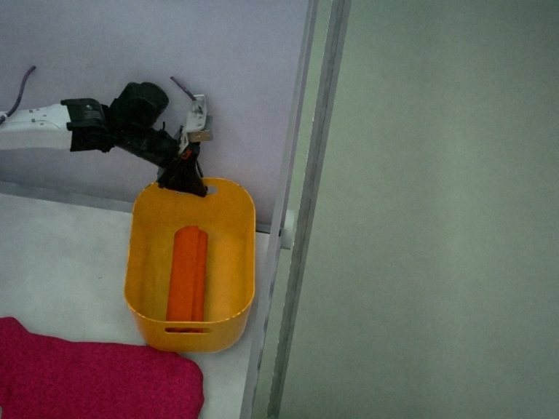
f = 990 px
Report the depth value at the spot at pixel column 266, row 318.
Answer:
Roughly 5.8 ft.
If you stretched a string from the spot at pixel column 97, row 413 straight to the spot at pixel column 332, row 65, how long would it be?
Answer:
Roughly 2.2 ft.
what is distance of the spot at pixel column 76, row 16 to the camera
Answer:
Roughly 5.2 ft.
